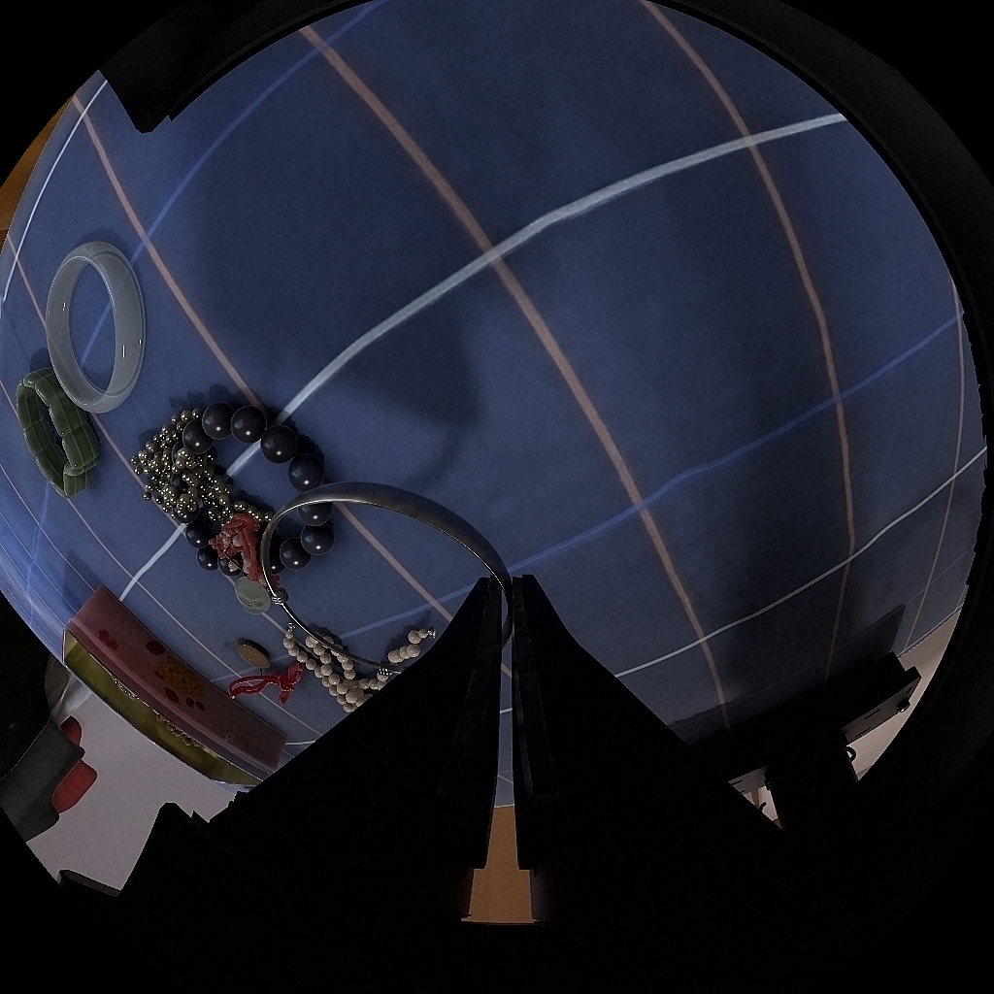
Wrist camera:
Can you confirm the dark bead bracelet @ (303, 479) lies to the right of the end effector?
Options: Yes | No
No
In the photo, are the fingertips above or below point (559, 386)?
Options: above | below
below
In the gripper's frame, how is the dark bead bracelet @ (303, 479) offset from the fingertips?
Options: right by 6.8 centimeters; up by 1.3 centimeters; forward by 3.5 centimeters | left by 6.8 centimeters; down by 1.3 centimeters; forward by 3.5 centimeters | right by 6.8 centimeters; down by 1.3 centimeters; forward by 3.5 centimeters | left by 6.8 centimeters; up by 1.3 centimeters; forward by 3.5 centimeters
left by 6.8 centimeters; up by 1.3 centimeters; forward by 3.5 centimeters
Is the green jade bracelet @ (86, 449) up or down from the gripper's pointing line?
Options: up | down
up
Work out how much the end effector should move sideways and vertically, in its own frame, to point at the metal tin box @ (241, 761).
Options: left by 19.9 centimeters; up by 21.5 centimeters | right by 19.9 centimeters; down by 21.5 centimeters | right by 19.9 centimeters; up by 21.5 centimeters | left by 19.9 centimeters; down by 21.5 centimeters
left by 19.9 centimeters; down by 21.5 centimeters
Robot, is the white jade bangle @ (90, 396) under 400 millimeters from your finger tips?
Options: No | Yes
Yes
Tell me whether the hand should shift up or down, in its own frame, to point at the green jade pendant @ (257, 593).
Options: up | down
down
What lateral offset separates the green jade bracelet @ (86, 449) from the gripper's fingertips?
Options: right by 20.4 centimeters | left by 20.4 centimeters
left by 20.4 centimeters
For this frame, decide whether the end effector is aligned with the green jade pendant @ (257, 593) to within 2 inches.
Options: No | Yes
No
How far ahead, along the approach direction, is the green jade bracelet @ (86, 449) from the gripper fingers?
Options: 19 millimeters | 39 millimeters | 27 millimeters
39 millimeters
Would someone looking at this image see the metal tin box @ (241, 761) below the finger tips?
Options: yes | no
yes
